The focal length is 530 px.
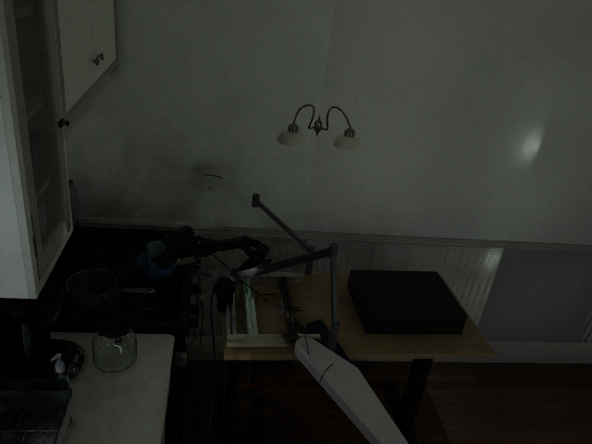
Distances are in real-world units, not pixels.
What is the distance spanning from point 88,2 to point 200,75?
0.699 meters

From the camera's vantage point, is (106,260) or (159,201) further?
(159,201)

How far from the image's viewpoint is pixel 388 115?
8.606ft

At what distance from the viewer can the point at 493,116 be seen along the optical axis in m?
2.689

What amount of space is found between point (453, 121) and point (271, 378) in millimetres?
1790

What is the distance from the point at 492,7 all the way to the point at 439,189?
36.27 inches

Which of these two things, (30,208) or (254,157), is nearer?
(30,208)

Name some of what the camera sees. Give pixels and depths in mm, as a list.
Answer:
- cabinet door (52, 222): 1526 mm
- saucepan (92, 291): 2154 mm
- stove grate (187, 281): 2310 mm

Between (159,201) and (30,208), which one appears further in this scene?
(159,201)

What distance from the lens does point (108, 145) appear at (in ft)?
8.321

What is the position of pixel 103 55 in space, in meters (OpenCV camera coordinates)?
(-0.710, -0.611, 1.942)

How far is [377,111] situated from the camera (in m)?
2.608

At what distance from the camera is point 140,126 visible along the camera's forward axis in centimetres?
250.9

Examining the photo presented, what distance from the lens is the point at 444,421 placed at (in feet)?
9.895

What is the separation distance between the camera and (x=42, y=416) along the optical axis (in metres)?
1.614

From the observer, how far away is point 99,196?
2.653 metres

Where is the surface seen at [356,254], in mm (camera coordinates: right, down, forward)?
(344, 187, 3000)

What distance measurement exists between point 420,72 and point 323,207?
836mm
